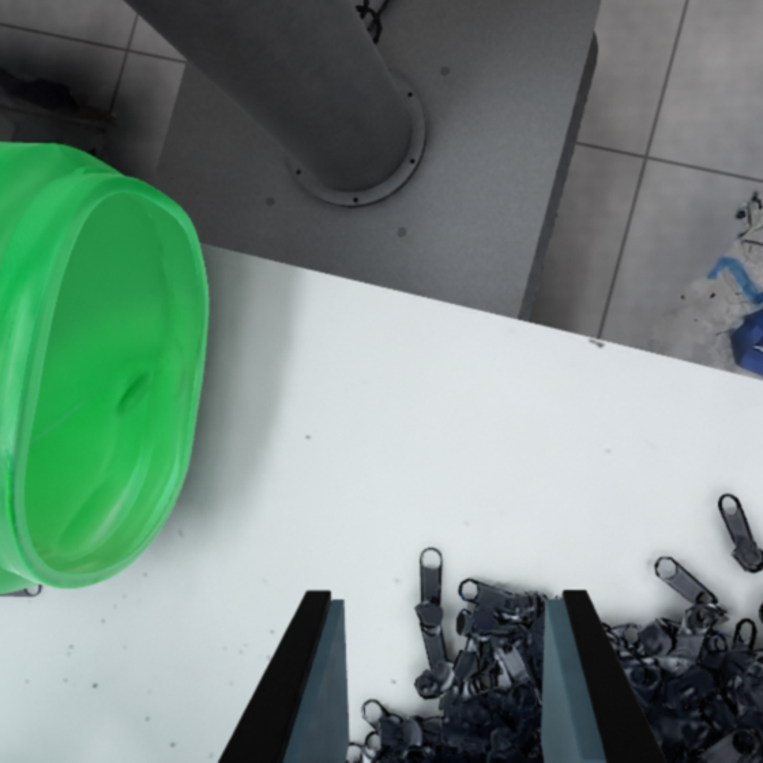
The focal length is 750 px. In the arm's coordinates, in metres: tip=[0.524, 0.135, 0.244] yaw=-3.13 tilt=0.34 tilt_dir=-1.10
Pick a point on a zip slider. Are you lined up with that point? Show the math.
Zip slider: pixel (747, 552)
Going straight down, the gripper lands at: (525, 514)
Gap right in the image: about 0.095 m
Gap up in the image: about -0.013 m
Image right, in the arm's axes = (cos(yaw), sin(yaw)) = (cos(-3.13), sin(-3.13)) = (-1.000, -0.012)
Image up, in the arm's axes = (-sin(yaw), cos(yaw)) = (0.012, -1.000)
Move = gap right * image right + gap up * image up = 0.095 * (-1.000, -0.012) + (-0.013) * (0.012, -1.000) = (-0.095, 0.012) m
Target = tip + move = (0.524, 0.135) + (-0.095, 0.012) = (0.429, 0.147) m
Distance to move = sqrt((-0.095)^2 + 0.012^2) = 0.096 m
Lined up (within 0.02 m)? 0.096 >= 0.02, so no
